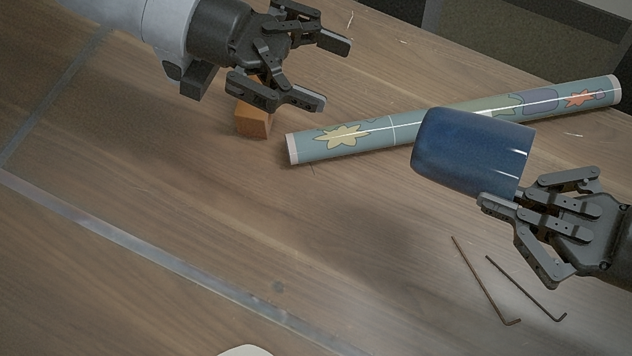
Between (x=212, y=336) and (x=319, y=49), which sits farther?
(x=319, y=49)

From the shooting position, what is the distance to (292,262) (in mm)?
866

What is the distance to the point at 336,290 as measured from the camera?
2.785 feet

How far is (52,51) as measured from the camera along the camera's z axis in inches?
39.87

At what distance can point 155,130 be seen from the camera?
0.952m

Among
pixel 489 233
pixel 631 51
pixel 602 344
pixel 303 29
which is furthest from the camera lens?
pixel 631 51

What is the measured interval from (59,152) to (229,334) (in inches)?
13.65

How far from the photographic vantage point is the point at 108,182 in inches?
36.14

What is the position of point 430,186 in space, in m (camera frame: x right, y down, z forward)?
(0.150, 0.011, 0.909)

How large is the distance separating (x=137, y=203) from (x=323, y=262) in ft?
0.837

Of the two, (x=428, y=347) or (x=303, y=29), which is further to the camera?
(x=428, y=347)

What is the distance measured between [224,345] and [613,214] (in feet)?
1.492

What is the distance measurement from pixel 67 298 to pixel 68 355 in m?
0.070

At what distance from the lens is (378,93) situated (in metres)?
0.973

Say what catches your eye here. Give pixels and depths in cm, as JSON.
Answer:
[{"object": "dark blue mug", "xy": [492, 166], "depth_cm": 64.4}, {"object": "blue wrapping paper roll", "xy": [560, 96], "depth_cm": 92.2}]

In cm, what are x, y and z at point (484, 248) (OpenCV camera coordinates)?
(21.1, 8.9, 87.0)

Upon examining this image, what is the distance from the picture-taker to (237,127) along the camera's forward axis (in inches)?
36.55

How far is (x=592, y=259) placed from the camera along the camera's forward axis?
2.017 ft
